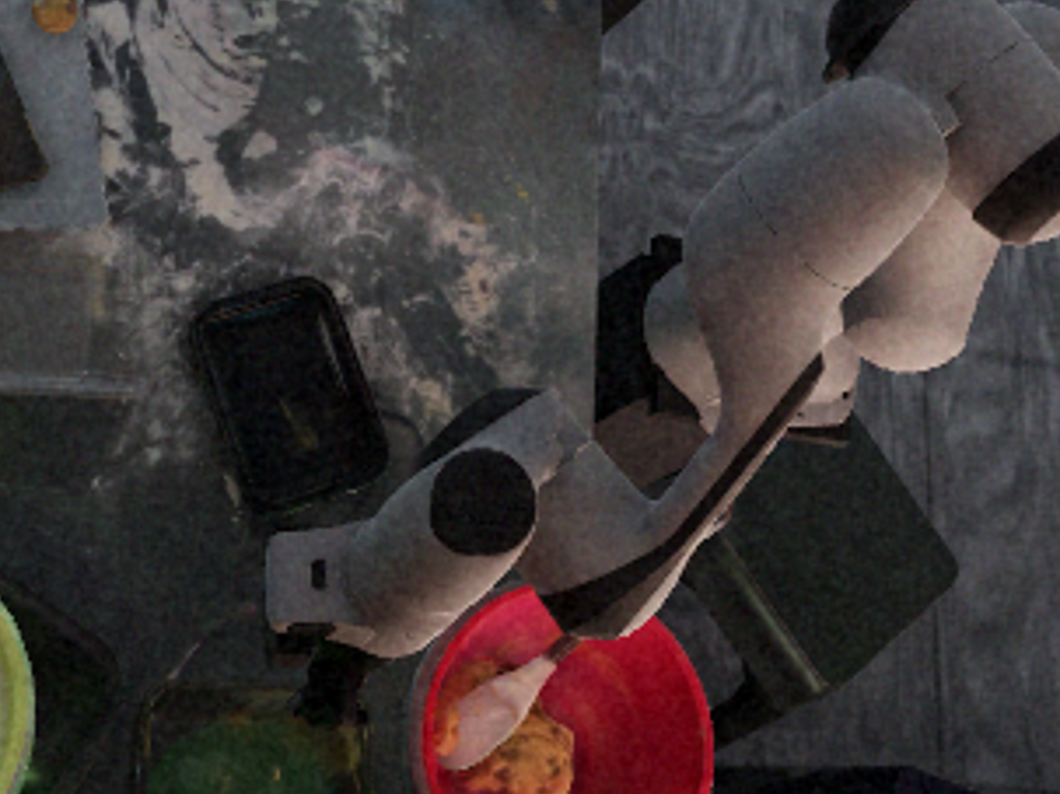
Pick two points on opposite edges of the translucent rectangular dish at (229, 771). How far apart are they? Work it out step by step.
Real span ~ 18.2 cm
Edges: (130, 774), (369, 774)
Span in pixels = 369 - 130 = 239 px
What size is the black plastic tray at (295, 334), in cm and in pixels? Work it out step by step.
Real span ~ 18.3 cm
Edges: (253, 290), (326, 500)
Span in pixels = sqrt((326 - 253)**2 + (500 - 290)**2) = 222 px
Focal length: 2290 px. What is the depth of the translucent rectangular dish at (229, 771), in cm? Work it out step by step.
Depth = focal length * real span / span in pixels = 2290 * 18.2 / 239 = 174.4 cm
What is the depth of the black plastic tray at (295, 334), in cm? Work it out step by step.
Depth = focal length * real span / span in pixels = 2290 * 18.3 / 222 = 188.8 cm
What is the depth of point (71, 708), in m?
1.702
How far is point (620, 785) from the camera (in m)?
1.869
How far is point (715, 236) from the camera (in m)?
1.449
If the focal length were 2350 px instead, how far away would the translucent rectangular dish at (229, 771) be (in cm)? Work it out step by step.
Depth = focal length * real span / span in pixels = 2350 * 18.2 / 239 = 179.0 cm
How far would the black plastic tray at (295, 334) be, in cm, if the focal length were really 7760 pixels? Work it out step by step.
Depth = focal length * real span / span in pixels = 7760 * 18.3 / 222 = 639.7 cm
